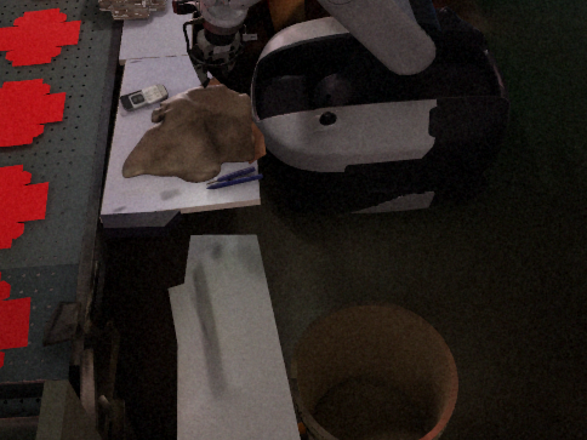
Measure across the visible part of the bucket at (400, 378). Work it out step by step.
Real span ≈ 34.6 cm
Edges: (291, 385), (458, 387)
Span in the image = √((458 - 291)² + (387 - 385)²) = 167 px
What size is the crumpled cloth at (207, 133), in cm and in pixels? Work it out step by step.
Real span ≈ 21.4 cm
Edges: (144, 133), (253, 133)
Span in the image = 253 - 144 = 109 px
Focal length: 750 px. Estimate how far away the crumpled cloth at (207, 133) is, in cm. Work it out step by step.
Distance = focal length · real span / span in the image = 750 · 21.4 / 109 = 147.2 cm
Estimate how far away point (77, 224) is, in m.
1.322
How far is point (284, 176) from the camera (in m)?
2.106
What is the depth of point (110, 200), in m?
1.358
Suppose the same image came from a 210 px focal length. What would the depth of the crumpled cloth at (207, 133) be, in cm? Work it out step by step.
Distance = focal length · real span / span in the image = 210 · 21.4 / 109 = 41.2 cm
